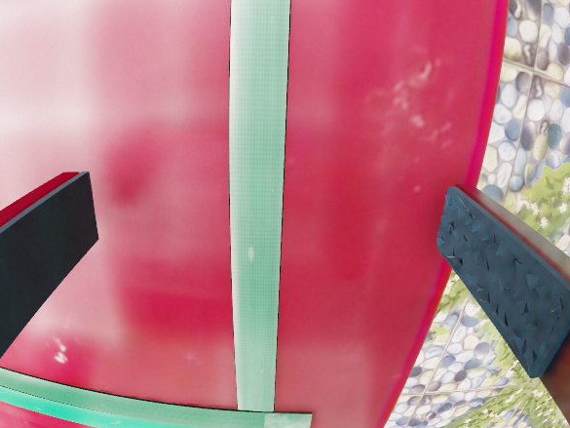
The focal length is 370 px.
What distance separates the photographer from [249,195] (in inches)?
4.18

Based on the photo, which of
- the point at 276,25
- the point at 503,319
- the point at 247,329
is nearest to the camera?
the point at 503,319

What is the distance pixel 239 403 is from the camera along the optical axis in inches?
5.56

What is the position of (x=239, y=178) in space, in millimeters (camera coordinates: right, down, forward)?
(-13, -10, 104)

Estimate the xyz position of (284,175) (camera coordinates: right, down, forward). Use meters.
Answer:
(0.000, -0.011, 0.105)

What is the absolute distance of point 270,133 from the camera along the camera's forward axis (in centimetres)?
9.9

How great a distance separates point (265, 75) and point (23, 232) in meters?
0.069

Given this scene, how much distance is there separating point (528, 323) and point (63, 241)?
9.8cm

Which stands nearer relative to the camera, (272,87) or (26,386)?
(272,87)

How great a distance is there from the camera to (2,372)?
0.455 feet

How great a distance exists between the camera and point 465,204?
0.083 meters

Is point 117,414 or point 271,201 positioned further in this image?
point 117,414

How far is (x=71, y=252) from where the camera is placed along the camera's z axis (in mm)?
81

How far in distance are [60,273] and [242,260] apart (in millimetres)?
55

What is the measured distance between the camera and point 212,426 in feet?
0.479

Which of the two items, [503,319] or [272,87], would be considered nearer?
[503,319]

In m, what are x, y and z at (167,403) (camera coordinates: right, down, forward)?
(-0.050, 0.081, 0.141)

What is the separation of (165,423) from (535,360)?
0.155 m

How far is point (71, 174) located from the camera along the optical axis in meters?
0.087

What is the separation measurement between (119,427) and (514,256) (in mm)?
180

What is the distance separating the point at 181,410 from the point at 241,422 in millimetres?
26

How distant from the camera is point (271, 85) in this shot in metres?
0.094

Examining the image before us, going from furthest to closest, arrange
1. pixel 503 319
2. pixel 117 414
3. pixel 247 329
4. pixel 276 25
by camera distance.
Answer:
1. pixel 117 414
2. pixel 247 329
3. pixel 276 25
4. pixel 503 319
